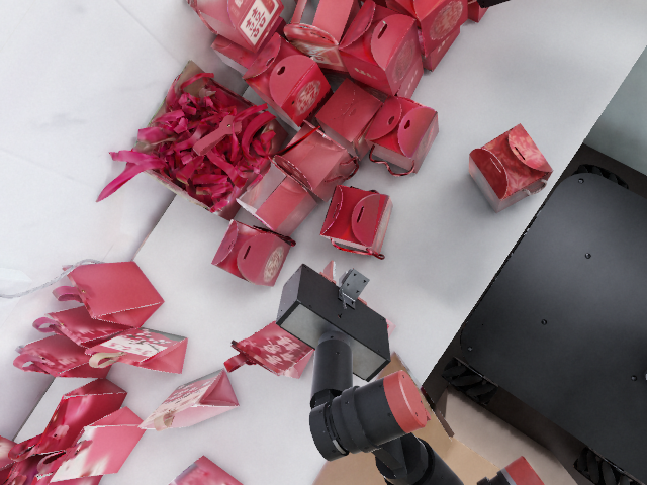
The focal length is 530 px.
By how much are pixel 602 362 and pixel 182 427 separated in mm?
925

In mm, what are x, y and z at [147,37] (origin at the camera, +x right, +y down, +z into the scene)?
(-267, -310, 804)

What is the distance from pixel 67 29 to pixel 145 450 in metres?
0.728

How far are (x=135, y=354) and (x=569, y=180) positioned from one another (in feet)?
3.435

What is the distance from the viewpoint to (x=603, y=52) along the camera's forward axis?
2.971ft

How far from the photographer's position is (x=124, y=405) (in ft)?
3.320

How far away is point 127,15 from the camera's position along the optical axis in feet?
2.469

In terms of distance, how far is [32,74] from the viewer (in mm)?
684

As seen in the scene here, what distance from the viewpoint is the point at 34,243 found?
0.854 meters

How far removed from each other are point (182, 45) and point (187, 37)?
1.6 centimetres

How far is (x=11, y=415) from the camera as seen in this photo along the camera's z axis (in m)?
1.070

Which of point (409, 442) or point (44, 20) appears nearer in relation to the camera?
point (409, 442)

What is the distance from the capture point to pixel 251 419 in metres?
0.950

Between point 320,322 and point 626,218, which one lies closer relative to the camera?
point 320,322

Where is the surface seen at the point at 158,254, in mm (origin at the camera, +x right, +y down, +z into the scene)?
(-326, 23, 1045)

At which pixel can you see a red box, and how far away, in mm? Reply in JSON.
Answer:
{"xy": [248, 259], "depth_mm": 890}

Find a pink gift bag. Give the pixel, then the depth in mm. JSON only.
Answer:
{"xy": [84, 456], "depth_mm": 902}

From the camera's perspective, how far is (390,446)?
51.1 cm

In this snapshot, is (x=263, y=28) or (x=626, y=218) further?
(x=626, y=218)
